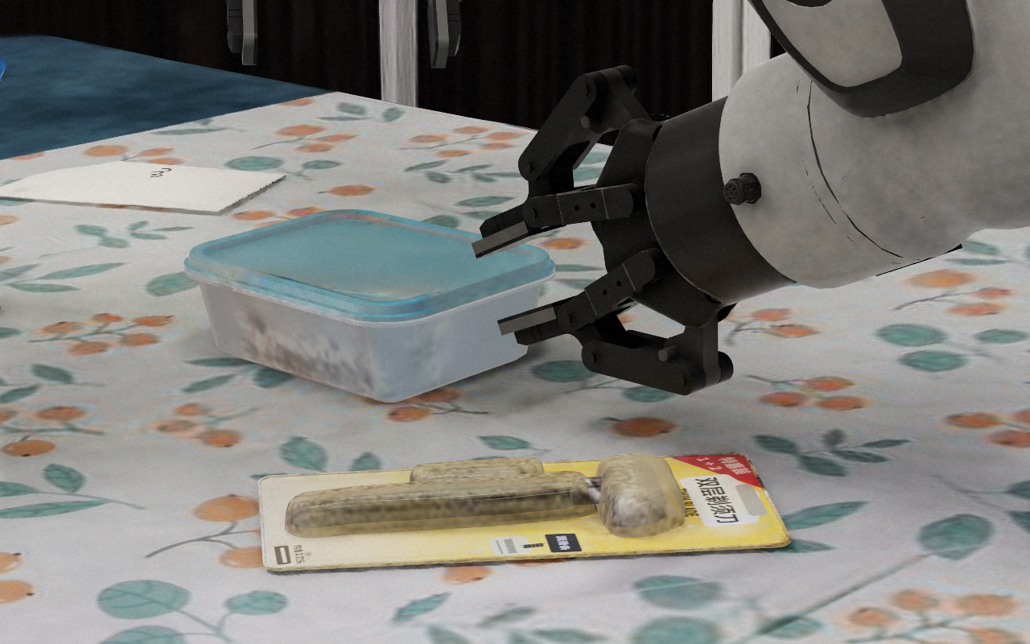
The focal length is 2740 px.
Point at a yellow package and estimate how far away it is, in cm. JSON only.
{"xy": [295, 518], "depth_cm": 101.8}
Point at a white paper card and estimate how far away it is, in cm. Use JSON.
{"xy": [180, 184], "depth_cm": 153.3}
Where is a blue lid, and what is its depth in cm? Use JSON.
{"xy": [376, 270], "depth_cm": 120.7}
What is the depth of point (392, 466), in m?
1.097
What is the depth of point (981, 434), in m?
1.125
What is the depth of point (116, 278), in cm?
136.3
